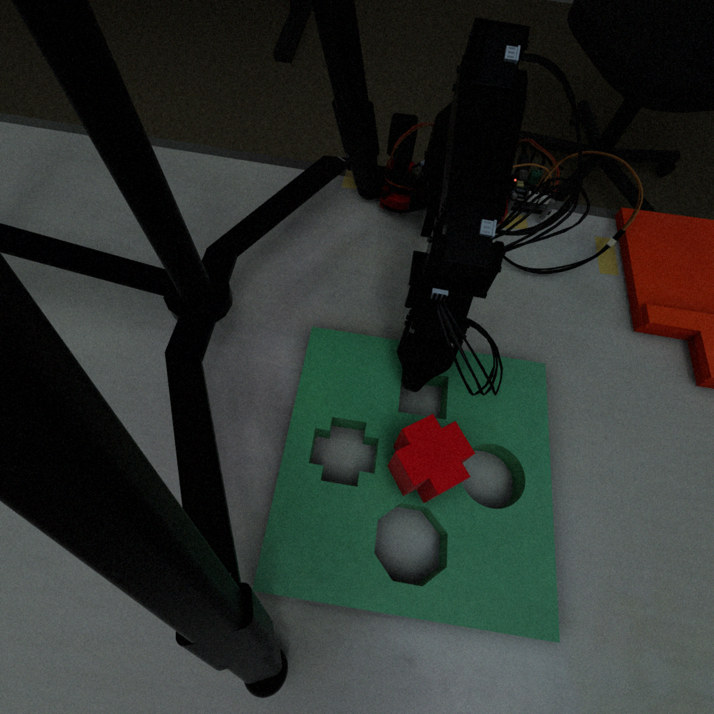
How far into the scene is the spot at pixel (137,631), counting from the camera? 0.244 meters.
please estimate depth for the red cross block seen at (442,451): 0.232 meters.
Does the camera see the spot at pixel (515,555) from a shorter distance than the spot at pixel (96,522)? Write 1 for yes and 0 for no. 0
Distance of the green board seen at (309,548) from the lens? 0.247 meters.
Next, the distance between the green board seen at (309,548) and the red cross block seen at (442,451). 0.097 meters.
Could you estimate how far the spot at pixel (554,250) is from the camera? 0.384 meters.
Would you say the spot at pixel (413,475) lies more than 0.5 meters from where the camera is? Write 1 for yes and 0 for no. 0
